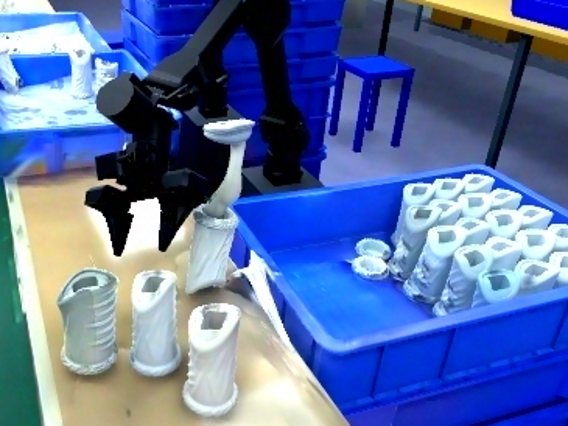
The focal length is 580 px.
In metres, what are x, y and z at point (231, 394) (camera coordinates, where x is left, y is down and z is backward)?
(0.063, 0.212, -0.685)

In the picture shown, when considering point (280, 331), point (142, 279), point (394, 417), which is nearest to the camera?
point (142, 279)

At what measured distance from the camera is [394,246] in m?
1.181

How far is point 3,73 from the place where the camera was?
1.490m

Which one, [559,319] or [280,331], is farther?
[559,319]

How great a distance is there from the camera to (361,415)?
2.694 ft

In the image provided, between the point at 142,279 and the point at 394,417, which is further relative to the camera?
the point at 394,417

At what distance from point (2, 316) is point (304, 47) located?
130.0 centimetres

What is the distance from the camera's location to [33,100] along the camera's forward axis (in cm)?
149.1

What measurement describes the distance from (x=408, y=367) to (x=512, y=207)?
44.6 cm

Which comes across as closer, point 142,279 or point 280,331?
point 142,279

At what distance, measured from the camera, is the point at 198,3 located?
160.5cm

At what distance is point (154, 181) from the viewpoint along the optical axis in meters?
0.770

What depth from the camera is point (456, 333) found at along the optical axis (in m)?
0.832

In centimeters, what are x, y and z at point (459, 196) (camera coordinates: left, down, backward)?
(-31.6, -3.1, -112.4)

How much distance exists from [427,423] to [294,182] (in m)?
0.525

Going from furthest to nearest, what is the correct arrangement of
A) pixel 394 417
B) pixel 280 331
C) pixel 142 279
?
1. pixel 394 417
2. pixel 280 331
3. pixel 142 279

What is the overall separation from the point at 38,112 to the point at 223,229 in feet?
2.791

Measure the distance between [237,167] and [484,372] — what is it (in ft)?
1.540

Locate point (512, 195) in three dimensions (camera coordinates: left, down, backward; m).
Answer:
(-0.413, -0.034, -1.142)

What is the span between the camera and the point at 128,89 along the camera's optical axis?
0.725 metres

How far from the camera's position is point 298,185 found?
1229 millimetres

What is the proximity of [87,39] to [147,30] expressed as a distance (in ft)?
1.423
